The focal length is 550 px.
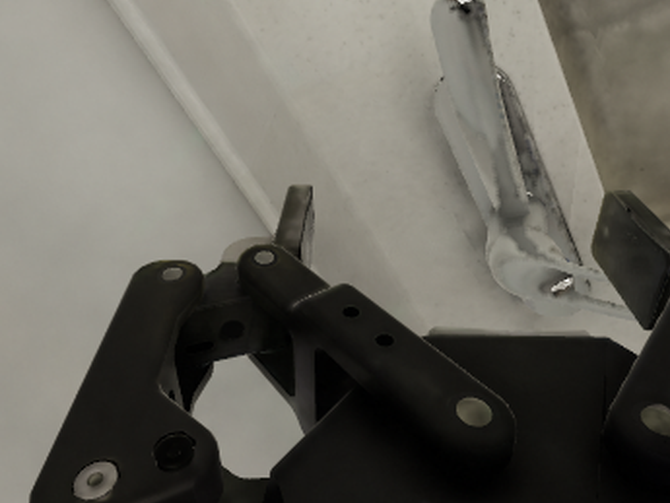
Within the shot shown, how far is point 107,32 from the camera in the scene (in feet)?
1.048

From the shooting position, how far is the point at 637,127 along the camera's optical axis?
1.760ft

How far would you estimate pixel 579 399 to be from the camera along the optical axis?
0.287 ft

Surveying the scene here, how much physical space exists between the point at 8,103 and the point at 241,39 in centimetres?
19.8

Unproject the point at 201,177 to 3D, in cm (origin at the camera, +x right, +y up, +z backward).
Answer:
(-8.7, 5.0, -35.9)

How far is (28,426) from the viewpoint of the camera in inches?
9.26

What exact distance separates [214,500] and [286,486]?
11 mm

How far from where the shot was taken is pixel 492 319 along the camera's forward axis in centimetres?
54.5

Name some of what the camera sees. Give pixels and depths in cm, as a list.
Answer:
- chrome faucet spout [457, 57]: 25.1 cm
- faucet lever handle [531, 253]: 36.5 cm

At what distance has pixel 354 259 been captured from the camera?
1.581 ft

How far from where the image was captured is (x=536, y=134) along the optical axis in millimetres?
413

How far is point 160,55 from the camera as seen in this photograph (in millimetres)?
339

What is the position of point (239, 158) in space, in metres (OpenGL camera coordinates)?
(-0.065, 0.066, -0.377)
